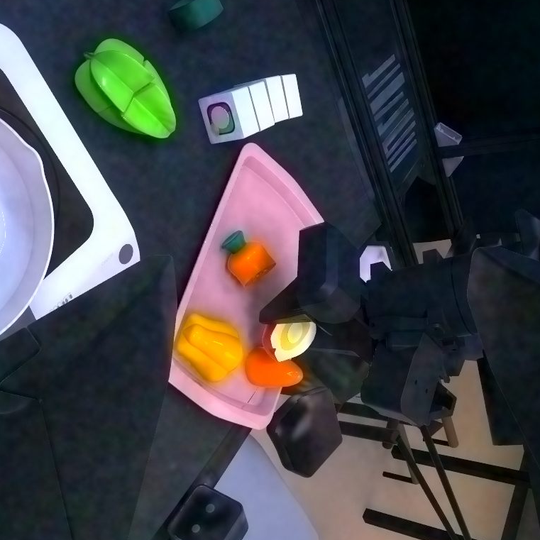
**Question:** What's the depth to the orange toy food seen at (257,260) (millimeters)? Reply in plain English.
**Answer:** It's roughly 476 millimeters from the lens.

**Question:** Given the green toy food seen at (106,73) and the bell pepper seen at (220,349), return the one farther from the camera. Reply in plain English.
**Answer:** the bell pepper

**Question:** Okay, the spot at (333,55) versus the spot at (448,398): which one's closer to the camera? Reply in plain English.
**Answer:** It's the spot at (448,398).

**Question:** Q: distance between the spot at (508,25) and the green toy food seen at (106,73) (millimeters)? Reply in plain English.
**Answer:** Just about 573 millimeters.

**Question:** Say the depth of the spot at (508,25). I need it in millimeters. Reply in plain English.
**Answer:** 730 millimeters.

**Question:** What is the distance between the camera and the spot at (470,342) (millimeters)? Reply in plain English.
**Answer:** It's about 800 millimeters away.

